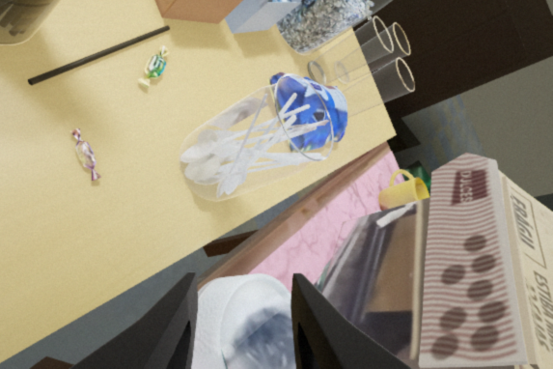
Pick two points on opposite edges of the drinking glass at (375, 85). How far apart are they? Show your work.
Real size ≈ 5.9 cm
Edge pixels: (371, 74), (382, 103)
Size in pixels = √((382 − 371)² + (103 − 74)²) = 31 px
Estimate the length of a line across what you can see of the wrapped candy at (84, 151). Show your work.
Real size ≈ 5.1 cm
Edge pixels: (73, 129), (98, 178)
Size in pixels = √((98 − 73)² + (178 − 129)²) = 55 px
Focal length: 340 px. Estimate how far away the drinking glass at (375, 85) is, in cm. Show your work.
Depth = focal length × real size ÷ size in pixels = 340 × 5.9 ÷ 31 = 64.7 cm
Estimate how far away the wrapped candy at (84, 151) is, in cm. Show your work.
Depth = focal length × real size ÷ size in pixels = 340 × 5.1 ÷ 55 = 31.5 cm
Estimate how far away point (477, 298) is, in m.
0.293
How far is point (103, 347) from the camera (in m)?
0.065
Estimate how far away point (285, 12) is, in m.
0.567
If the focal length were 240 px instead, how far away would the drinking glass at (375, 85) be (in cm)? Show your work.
Depth = focal length × real size ÷ size in pixels = 240 × 5.9 ÷ 31 = 45.7 cm
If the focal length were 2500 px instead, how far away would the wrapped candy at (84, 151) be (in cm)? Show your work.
Depth = focal length × real size ÷ size in pixels = 2500 × 5.1 ÷ 55 = 231.8 cm
